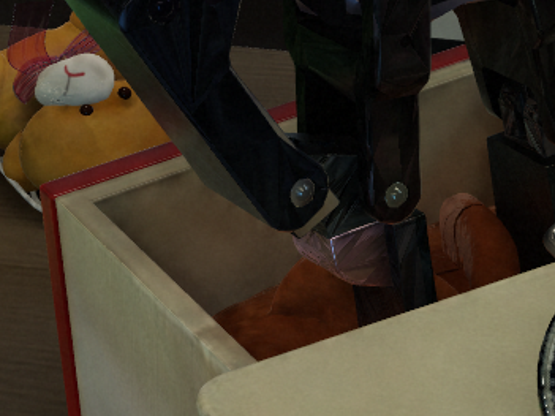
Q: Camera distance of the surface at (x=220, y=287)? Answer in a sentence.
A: From where the picture was taken, the surface at (x=220, y=287) is about 59.4 centimeters away.
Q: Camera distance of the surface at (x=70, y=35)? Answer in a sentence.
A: From where the picture was taken, the surface at (x=70, y=35) is about 73.7 centimeters away.
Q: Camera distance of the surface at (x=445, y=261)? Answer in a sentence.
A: From where the picture was taken, the surface at (x=445, y=261) is about 57.8 centimeters away.
